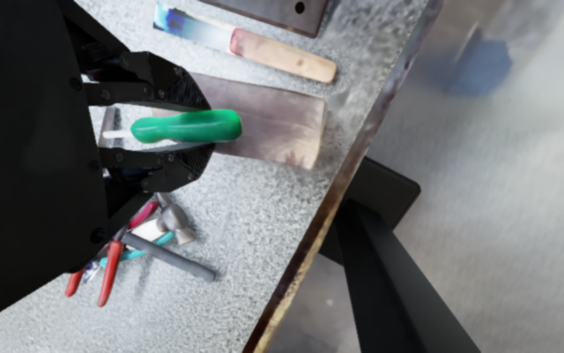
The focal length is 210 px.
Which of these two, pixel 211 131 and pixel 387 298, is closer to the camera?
pixel 211 131

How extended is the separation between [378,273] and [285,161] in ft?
1.553

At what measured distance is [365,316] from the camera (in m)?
0.492

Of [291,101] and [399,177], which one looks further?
[399,177]

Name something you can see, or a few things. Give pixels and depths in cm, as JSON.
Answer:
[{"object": "red handled pliers", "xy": [142, 219], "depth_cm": 29.8}, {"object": "small hammer", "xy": [171, 219], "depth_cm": 29.7}, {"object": "green screwdriver", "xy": [186, 128], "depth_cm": 16.8}, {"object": "flat scraper", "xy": [225, 35], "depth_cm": 25.5}, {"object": "dark grey rod", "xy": [133, 242], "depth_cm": 29.6}]

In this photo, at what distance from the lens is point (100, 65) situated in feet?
0.308

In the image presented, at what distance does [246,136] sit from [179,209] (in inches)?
7.06

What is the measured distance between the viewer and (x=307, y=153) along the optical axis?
19.8 cm

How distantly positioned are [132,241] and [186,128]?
22.3 cm

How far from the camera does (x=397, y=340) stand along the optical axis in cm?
37.8

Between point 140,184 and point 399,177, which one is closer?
point 140,184

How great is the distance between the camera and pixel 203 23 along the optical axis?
0.257m

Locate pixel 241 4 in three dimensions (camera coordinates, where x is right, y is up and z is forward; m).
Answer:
(-0.046, 0.195, 0.243)

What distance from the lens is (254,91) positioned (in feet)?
0.633

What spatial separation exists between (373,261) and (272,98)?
54.7 cm

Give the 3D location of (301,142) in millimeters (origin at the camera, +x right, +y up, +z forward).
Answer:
(18, 31, 197)

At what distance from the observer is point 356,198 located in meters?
1.051

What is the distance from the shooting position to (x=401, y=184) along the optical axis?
3.294 feet
